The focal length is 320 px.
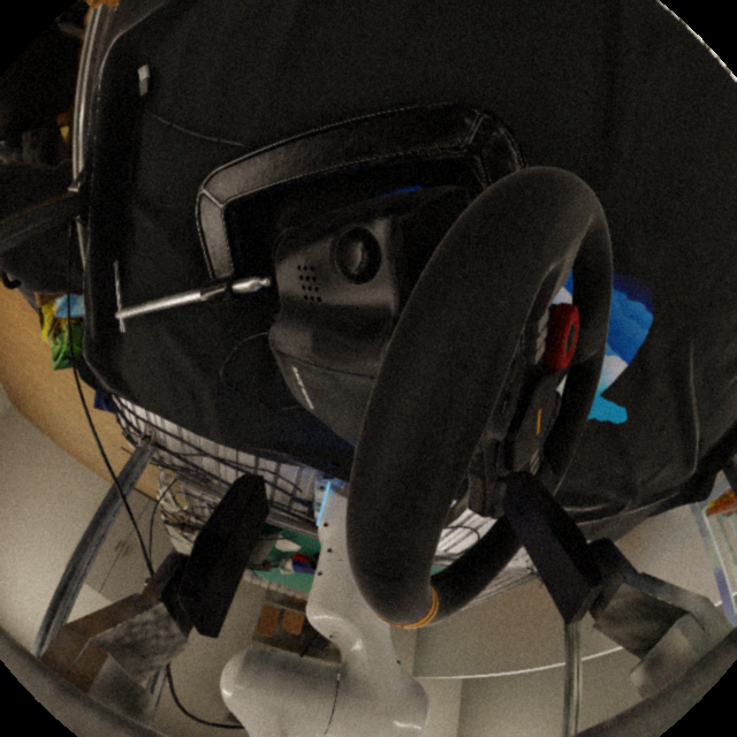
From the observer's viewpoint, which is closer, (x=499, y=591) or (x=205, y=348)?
(x=205, y=348)

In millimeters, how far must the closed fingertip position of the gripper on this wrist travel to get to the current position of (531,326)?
96

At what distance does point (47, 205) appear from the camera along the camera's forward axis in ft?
0.661

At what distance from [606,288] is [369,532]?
0.224 meters

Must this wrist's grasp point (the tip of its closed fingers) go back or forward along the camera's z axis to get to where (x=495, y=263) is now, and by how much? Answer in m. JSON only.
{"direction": "back", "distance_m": 0.032}

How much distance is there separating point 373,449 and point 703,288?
0.444 meters

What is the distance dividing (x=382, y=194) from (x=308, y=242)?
10.4cm

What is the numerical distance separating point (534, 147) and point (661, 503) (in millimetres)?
751

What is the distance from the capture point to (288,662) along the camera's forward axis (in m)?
0.250

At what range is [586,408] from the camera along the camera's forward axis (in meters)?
0.243

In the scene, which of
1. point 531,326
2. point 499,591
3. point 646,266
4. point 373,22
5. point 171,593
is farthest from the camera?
point 499,591

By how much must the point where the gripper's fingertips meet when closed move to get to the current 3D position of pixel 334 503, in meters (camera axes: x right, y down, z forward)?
(-0.056, 0.155, 0.339)

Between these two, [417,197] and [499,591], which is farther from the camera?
[499,591]

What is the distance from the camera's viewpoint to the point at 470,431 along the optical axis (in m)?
0.074

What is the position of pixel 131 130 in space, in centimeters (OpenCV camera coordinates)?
(-27.4, -27.5, 22.9)

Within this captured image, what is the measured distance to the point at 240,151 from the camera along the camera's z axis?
0.246m

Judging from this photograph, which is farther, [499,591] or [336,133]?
[499,591]

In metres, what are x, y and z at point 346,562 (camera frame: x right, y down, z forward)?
(-0.029, 0.247, 0.361)

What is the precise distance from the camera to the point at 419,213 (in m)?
0.172

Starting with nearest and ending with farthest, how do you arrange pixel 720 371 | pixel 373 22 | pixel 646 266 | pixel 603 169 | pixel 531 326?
pixel 531 326, pixel 373 22, pixel 603 169, pixel 646 266, pixel 720 371

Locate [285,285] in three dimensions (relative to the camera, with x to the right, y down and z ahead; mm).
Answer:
(-68, -68, 252)

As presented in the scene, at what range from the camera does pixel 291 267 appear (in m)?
0.230

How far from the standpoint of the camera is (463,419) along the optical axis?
7.2 centimetres

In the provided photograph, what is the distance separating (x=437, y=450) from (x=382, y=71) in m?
0.293

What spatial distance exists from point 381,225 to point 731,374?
1.850ft

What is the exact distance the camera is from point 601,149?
18.8 cm

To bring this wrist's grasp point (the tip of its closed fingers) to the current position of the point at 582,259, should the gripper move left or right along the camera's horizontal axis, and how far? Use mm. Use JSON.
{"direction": "right", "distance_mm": 134}
